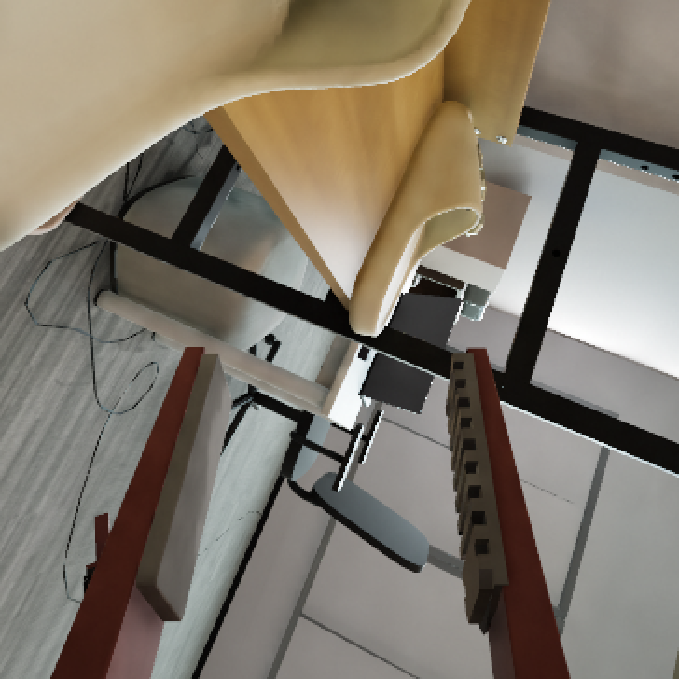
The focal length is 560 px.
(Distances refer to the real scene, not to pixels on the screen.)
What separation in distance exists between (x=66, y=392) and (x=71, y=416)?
109 millimetres

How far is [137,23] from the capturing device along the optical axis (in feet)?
0.328

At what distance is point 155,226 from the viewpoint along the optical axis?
1.466m

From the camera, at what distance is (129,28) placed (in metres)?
0.099

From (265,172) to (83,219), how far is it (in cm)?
46.5

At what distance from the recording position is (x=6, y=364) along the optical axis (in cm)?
141.0

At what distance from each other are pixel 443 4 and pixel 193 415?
0.356 ft

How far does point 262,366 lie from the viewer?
148.0 cm

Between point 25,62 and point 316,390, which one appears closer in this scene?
point 25,62

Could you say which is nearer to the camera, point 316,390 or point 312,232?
point 312,232

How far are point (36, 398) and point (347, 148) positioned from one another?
148.5cm

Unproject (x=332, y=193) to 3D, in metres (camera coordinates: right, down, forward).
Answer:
(-0.004, -0.093, 0.334)

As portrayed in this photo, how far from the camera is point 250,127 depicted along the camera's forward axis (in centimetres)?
21.0

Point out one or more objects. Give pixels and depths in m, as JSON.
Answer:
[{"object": "cream slipper", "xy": [441, 207], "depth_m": 0.479}, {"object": "furniture", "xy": [346, 383], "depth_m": 1.477}]

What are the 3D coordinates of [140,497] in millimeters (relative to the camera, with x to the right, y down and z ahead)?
(-31, 23, 101)

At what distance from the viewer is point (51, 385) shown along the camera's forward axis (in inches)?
62.96

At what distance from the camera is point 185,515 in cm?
10.5

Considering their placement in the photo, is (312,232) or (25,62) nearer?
(25,62)
